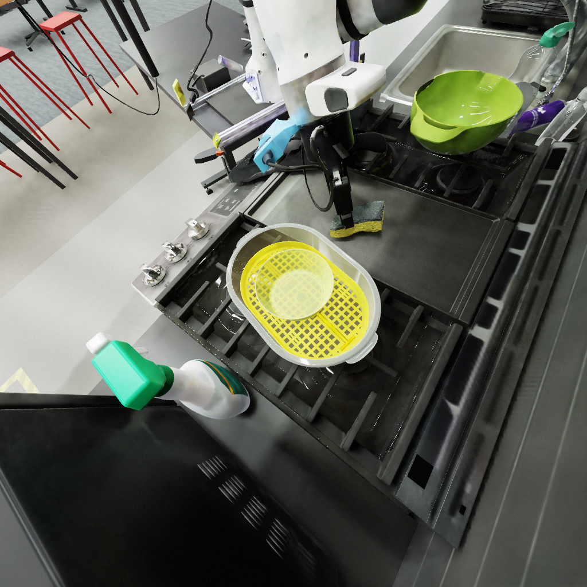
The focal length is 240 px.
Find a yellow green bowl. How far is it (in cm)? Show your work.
Position in the image: (291, 292)
Edges: (267, 311), (321, 257)
Span in pixels = √((321 − 267)² + (311 − 257)²) = 76 px
True span ≈ 11.9 cm
Depth = focal length × true span ÷ span in pixels = 240 × 11.9 ÷ 76 = 37.6 cm
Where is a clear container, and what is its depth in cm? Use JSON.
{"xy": [268, 236], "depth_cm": 41.8}
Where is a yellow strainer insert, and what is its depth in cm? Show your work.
Position in the image: (263, 253)
Edges: (271, 334), (338, 267)
Span in pixels = √((338 − 271)² + (334 − 267)²) = 95 px
True span ≈ 15.7 cm
Depth = focal length × true span ÷ span in pixels = 240 × 15.7 ÷ 95 = 39.7 cm
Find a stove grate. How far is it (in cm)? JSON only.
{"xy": [380, 468], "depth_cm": 31.8}
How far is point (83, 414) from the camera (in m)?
0.262
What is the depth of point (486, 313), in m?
0.371
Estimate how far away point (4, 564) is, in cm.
14.0
